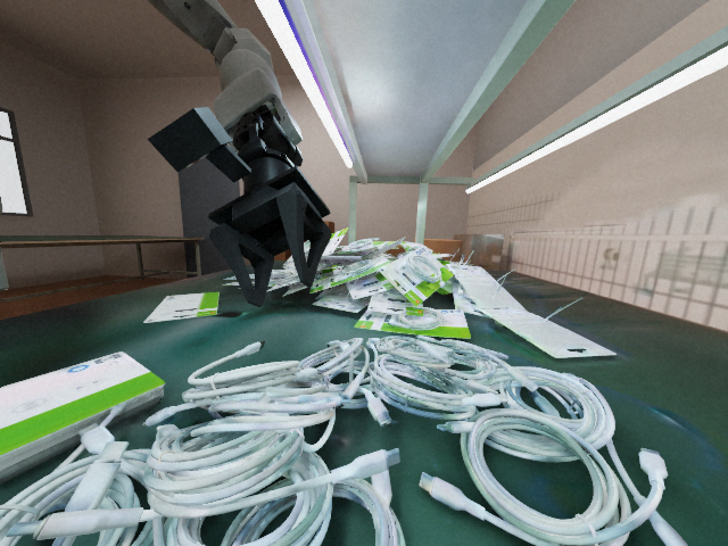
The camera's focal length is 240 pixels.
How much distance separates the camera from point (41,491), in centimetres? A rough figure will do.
11
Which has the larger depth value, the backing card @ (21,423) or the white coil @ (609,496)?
backing card
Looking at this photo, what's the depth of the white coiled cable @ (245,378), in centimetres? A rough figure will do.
15
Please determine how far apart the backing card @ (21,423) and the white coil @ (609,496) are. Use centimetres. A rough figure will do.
35
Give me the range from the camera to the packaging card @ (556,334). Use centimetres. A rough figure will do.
36
